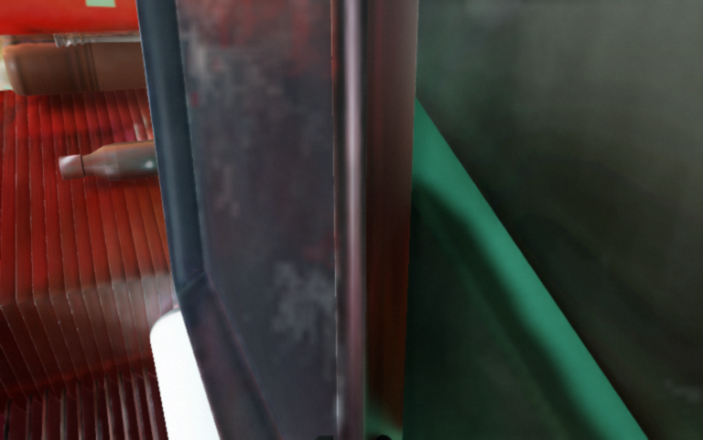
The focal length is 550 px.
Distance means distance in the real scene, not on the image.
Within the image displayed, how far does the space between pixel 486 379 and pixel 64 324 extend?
41.2 centimetres

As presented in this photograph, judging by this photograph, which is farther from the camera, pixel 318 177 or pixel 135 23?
pixel 135 23

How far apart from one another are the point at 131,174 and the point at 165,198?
127 millimetres

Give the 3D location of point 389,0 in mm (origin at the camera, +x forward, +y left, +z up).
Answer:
(75, -5, 30)

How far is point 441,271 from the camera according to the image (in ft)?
0.34

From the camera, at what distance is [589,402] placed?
86 millimetres

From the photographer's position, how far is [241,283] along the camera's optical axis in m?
0.26

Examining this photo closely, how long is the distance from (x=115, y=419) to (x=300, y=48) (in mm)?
415

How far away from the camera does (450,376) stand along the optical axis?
107 mm

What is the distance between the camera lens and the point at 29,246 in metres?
0.43

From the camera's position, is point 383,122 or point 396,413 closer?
point 383,122

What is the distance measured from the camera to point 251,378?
0.881 feet

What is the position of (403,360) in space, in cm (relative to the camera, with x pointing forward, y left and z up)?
(10.8, -1.0, -2.8)

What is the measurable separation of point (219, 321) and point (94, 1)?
0.771 feet

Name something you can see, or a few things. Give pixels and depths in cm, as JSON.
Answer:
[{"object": "bottle", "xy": [110, 169], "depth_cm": 46.6}]

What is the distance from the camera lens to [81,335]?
1.441 feet

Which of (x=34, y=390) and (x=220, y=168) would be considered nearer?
(x=220, y=168)

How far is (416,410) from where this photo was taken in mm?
123
